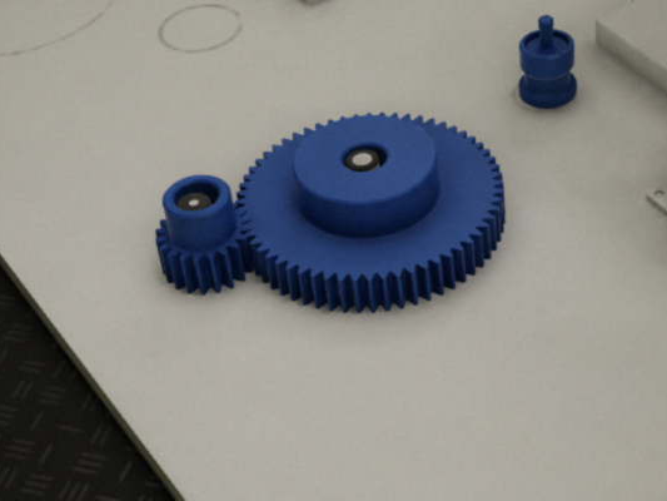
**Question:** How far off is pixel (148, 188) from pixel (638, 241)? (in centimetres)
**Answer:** 12.1 cm

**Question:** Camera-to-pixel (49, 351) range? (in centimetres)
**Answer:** 41.4 cm

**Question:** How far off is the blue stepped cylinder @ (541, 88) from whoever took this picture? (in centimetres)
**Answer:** 45.0 cm

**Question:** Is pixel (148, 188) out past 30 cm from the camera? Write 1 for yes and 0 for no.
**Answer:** 1

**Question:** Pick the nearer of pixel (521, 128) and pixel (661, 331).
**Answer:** pixel (661, 331)

